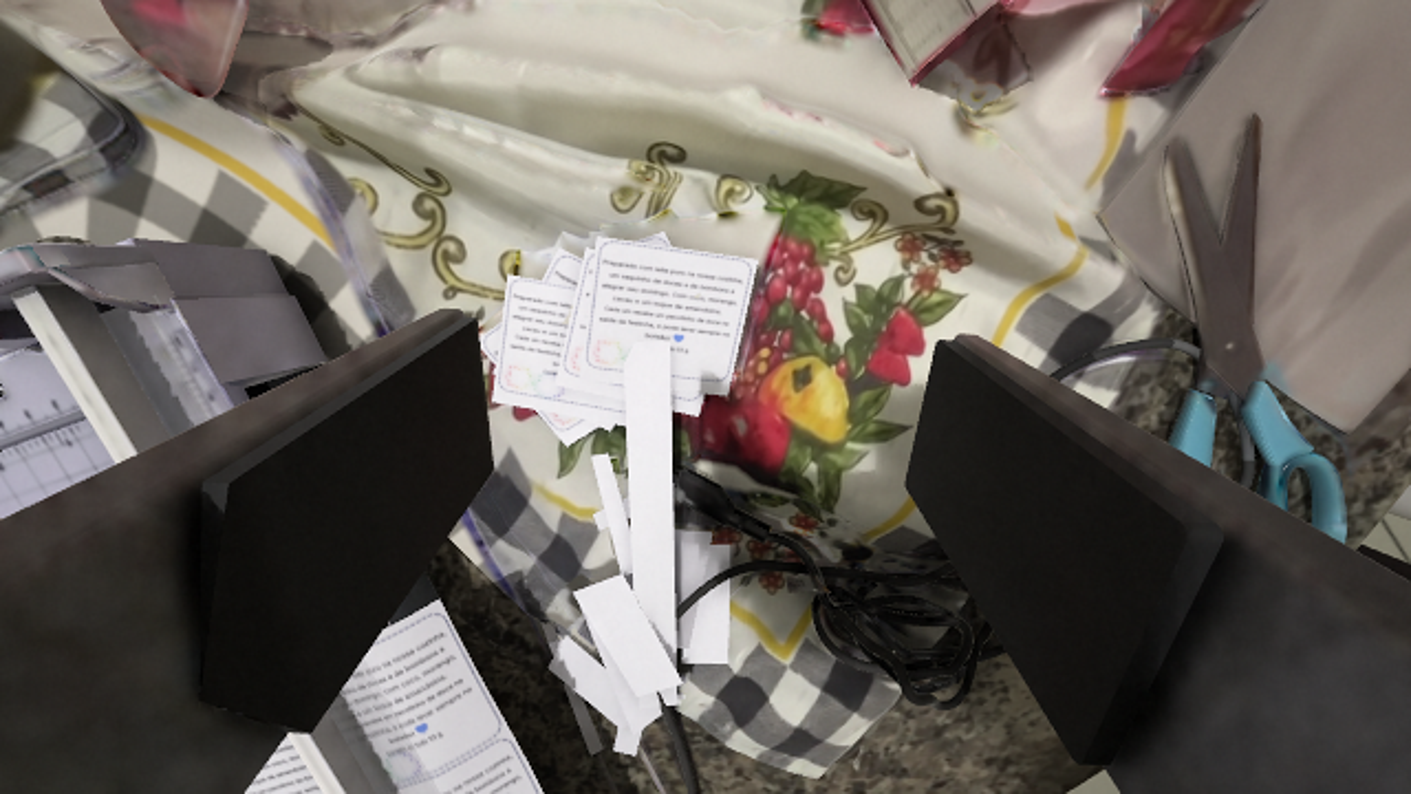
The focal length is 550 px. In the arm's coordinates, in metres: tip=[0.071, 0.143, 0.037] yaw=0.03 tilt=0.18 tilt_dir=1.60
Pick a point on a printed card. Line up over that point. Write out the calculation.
Printed card: at (627, 279)
Where the gripper would land: (703, 331)
Offset right in the image: about -0.030 m
Offset up in the image: about 0.019 m
Image right, in the arm's axes = (cos(yaw), sin(yaw)) = (cos(0.03), sin(0.03)) = (1.000, 0.030)
Image up, in the arm's axes = (-sin(yaw), cos(yaw)) = (-0.030, 1.000)
Move = offset right * image right + offset up * image up = -0.030 * (1.000, 0.030) + 0.019 * (-0.030, 1.000) = (-0.031, 0.018) m
New position = tip + move = (0.071, 0.143) + (-0.031, 0.018) = (0.040, 0.161) m
Distance to move = sqrt((-0.031)^2 + 0.018^2) = 0.036 m
Lined up already (within 0.02 m)? 0.036 >= 0.02, so no
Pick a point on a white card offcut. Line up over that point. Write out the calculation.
White card offcut: at (614, 508)
Where the gripper would land: (703, 331)
Offset right in the image: about -0.036 m
Offset up in the image: about -0.082 m
Image right, in the arm's axes = (cos(yaw), sin(yaw)) = (cos(0.03), sin(0.03)) = (1.000, 0.030)
Image up, in the arm's axes = (-sin(yaw), cos(yaw)) = (-0.030, 1.000)
Move = offset right * image right + offset up * image up = -0.036 * (1.000, 0.030) + (-0.082) * (-0.030, 1.000) = (-0.034, -0.083) m
New position = tip + move = (0.071, 0.143) + (-0.034, -0.083) = (0.037, 0.060) m
Distance to move = sqrt((-0.034)^2 + (-0.083)^2) = 0.090 m
Lined up already (within 0.02 m)? 0.090 >= 0.02, so no
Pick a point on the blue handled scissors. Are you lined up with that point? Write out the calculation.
Blue handled scissors: at (1222, 305)
Where the gripper would land: (703, 331)
Offset right in the image: about 0.214 m
Offset up in the image: about 0.021 m
Image right, in the arm's axes = (cos(yaw), sin(yaw)) = (cos(0.03), sin(0.03)) = (1.000, 0.030)
Image up, in the arm's axes = (-sin(yaw), cos(yaw)) = (-0.030, 1.000)
Move = offset right * image right + offset up * image up = 0.214 * (1.000, 0.030) + 0.021 * (-0.030, 1.000) = (0.213, 0.027) m
New position = tip + move = (0.071, 0.143) + (0.213, 0.027) = (0.284, 0.170) m
Distance to move = sqrt(0.213^2 + 0.027^2) = 0.215 m
Lined up (within 0.02 m)? 0.215 >= 0.02, so no
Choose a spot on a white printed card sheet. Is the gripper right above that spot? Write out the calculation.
White printed card sheet: at (431, 709)
Where the gripper would land: (703, 331)
Offset right in the image: about -0.094 m
Offset up in the image: about -0.139 m
Image right, in the arm's axes = (cos(yaw), sin(yaw)) = (cos(0.03), sin(0.03)) = (1.000, 0.030)
Image up, in the arm's axes = (-sin(yaw), cos(yaw)) = (-0.030, 1.000)
Move = offset right * image right + offset up * image up = -0.094 * (1.000, 0.030) + (-0.139) * (-0.030, 1.000) = (-0.090, -0.142) m
New position = tip + move = (0.071, 0.143) + (-0.090, -0.142) = (-0.019, 0.001) m
Distance to move = sqrt((-0.090)^2 + (-0.142)^2) = 0.168 m
Lined up (within 0.02 m)? 0.168 >= 0.02, so no
